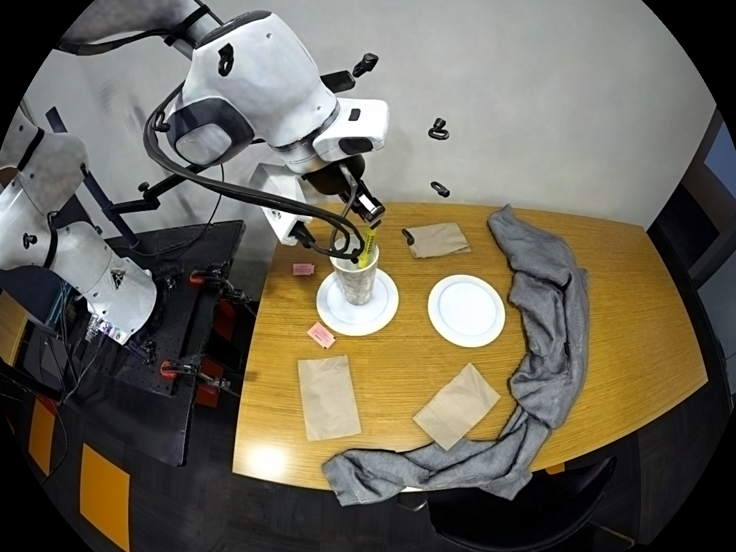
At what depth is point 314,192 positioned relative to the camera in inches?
31.65

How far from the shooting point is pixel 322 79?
400mm

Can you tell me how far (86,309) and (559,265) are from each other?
1335 millimetres

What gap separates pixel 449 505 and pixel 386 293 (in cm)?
64.1

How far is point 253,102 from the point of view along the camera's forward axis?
0.178m

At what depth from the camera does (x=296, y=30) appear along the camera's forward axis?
1.330ft

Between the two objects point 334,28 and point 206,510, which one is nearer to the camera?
point 334,28

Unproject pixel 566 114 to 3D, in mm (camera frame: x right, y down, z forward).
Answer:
(559, -455, 509)

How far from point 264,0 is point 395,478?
3.233ft

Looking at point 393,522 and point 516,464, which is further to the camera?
point 393,522

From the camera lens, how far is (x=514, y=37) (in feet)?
1.241

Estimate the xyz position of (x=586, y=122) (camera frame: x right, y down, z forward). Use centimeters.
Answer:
(64.6, -45.2, 51.0)

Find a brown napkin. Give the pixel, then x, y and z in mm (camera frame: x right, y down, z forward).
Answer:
(447,240), at (214, -95, 694)

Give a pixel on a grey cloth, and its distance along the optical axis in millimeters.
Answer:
[548, 401], 394 millimeters

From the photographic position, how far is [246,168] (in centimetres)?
71.6

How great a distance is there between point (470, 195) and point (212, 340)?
859mm

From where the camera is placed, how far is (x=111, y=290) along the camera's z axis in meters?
0.332

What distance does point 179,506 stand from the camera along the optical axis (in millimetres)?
781

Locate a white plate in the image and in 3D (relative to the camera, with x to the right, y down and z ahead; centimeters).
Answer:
[466, 299], at (22.5, 5.3, 58.3)

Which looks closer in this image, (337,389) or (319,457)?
(319,457)
